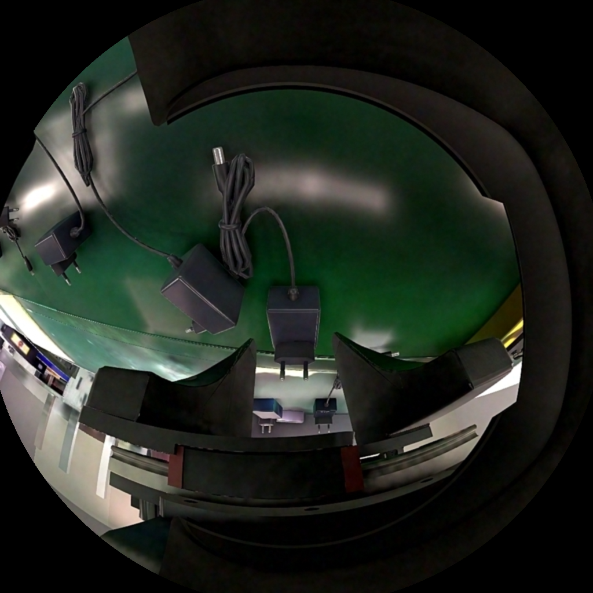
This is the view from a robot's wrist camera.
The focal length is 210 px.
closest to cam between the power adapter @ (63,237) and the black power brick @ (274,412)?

power adapter

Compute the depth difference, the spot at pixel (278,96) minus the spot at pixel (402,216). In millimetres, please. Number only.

-48

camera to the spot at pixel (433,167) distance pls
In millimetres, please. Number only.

96

